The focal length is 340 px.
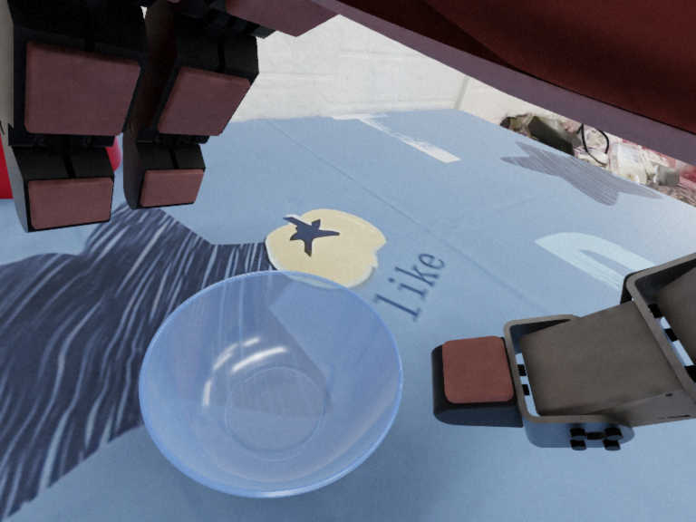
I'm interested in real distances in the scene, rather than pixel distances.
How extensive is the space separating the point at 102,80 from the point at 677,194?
1053mm

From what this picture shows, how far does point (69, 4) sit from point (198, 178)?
0.075 m

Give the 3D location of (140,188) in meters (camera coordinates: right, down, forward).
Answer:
(-0.085, -0.030, 0.140)

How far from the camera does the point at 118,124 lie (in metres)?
0.109

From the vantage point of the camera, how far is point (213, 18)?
0.099m

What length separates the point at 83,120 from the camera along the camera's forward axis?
0.101m

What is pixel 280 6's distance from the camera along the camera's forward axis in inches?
3.30

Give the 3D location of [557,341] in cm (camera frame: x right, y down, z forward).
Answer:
(6.7, 2.6, 11.0)

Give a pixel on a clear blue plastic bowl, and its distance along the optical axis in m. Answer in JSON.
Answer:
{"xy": [309, 370], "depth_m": 0.176}

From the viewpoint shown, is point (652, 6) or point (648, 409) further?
point (648, 409)

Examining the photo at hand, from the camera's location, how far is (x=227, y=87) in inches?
4.52

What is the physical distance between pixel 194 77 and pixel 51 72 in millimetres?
35

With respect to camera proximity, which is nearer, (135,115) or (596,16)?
(596,16)

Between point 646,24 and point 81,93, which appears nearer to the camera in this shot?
point 646,24

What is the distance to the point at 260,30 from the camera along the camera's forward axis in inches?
4.25

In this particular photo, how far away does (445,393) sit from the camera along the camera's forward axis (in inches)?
4.38

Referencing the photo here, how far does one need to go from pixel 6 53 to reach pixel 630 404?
7.05 inches

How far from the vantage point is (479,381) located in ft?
0.357
